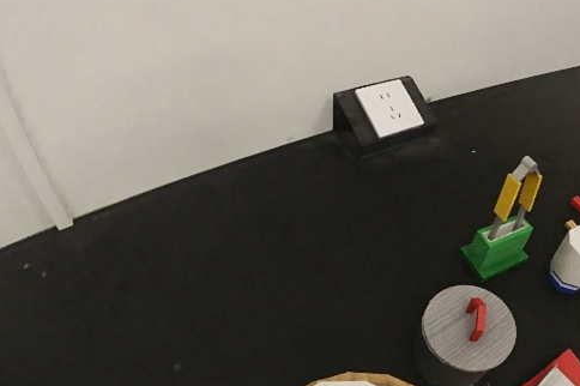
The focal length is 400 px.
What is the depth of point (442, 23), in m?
0.609
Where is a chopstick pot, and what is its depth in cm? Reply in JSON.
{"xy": [571, 255], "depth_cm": 38.7}
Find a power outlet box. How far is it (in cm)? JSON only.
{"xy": [388, 128], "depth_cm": 59.0}
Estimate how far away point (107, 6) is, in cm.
36.3
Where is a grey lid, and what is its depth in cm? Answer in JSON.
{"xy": [479, 335], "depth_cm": 30.2}
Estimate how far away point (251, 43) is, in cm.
48.4
